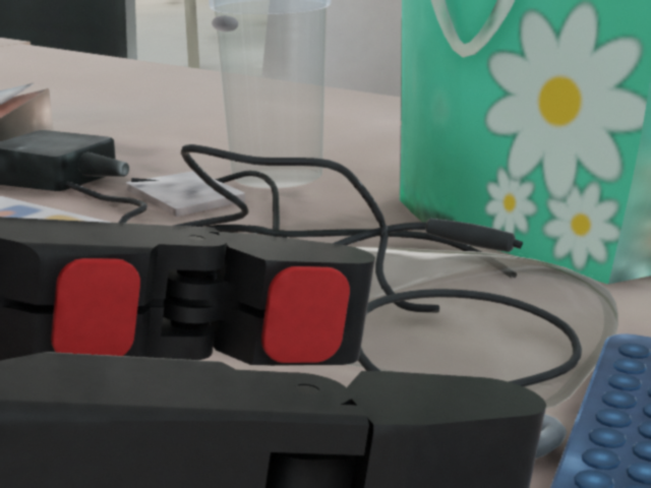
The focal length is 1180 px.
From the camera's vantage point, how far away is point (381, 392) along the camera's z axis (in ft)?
0.96

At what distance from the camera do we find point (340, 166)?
0.61 metres

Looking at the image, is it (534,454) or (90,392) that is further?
(534,454)

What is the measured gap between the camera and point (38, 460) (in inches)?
9.95

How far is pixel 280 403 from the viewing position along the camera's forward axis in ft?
0.90

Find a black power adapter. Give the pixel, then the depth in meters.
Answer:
(43, 151), 0.884 meters

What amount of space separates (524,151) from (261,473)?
0.47m

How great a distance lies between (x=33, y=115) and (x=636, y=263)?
0.52 meters

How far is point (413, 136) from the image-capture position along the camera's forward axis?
0.80 meters

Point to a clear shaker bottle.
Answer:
(255, 55)

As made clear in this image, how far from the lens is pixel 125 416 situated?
25.6cm

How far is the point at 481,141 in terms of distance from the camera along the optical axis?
726mm

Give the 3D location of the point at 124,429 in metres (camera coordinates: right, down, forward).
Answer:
(-0.043, 0.040, 0.256)

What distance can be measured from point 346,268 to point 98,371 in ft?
0.49

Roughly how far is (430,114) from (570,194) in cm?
12.4

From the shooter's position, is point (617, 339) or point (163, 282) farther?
point (617, 339)

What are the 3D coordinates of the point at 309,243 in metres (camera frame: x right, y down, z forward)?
(-0.006, 0.000, 0.429)

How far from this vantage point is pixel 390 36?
136.3 cm

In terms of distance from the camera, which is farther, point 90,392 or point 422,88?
point 422,88
